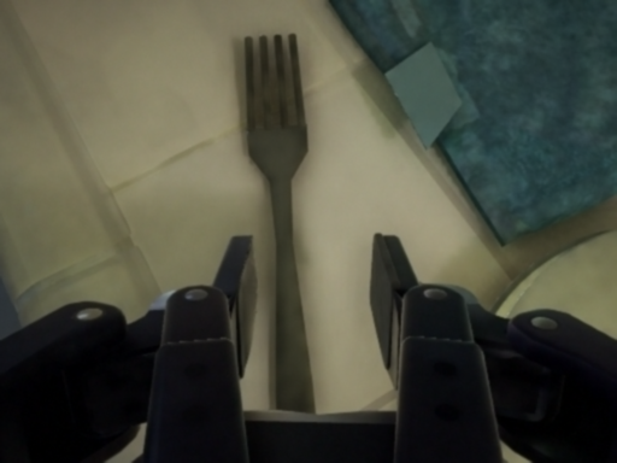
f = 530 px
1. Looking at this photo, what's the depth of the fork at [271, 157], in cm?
19.4
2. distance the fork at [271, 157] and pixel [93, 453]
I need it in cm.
12.2
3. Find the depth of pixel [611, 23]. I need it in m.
0.205
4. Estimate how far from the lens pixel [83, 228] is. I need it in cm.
18.9
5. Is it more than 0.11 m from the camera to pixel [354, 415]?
No.
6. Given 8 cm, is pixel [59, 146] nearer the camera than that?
No.
